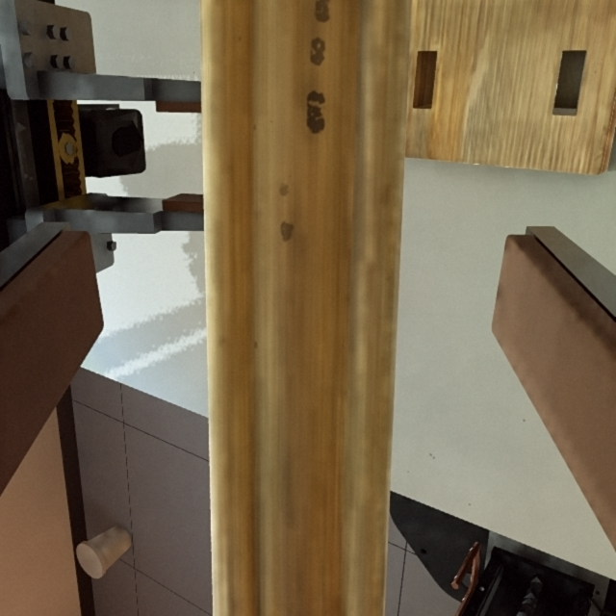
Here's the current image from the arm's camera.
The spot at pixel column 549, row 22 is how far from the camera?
33.3 cm

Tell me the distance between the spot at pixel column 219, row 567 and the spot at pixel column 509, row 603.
87.3 cm

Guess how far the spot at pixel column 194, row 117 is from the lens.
51.8 cm

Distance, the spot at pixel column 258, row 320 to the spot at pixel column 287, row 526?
4.0 cm

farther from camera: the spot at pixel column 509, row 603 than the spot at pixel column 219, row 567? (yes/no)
Yes

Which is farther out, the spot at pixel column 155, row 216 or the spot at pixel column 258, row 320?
The spot at pixel column 155, row 216

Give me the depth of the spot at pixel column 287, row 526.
11.6 cm

